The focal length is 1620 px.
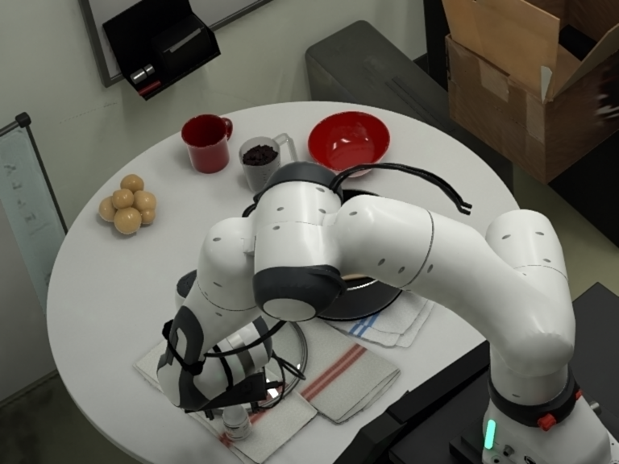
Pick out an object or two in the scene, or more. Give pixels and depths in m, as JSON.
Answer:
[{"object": "red striped towel", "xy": [344, 379], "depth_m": 2.839}, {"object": "white towel", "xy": [409, 317], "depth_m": 2.911}, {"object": "red mug", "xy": [213, 136], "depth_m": 3.233}, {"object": "white container", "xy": [243, 431], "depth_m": 2.763}]

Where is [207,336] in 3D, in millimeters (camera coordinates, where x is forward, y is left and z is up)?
(2289, 144, -147)

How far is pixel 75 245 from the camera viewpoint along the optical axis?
312.4cm

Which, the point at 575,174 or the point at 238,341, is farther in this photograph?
the point at 575,174

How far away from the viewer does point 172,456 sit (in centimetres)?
278.4

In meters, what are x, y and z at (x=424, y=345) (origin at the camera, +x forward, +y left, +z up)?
(2.878, -0.204, -0.202)

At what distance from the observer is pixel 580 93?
3.255m

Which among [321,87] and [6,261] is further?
[321,87]

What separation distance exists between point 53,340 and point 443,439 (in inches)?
32.71

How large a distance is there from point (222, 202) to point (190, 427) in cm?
52.2

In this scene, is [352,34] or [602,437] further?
[352,34]

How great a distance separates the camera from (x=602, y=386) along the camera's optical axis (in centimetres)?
254.5

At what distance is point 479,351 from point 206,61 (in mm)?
1292

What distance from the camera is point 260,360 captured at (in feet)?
8.093

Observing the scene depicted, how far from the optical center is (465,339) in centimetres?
287.7

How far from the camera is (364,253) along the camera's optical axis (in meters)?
2.067

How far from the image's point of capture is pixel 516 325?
211.6 centimetres

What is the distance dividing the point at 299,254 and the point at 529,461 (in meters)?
0.550
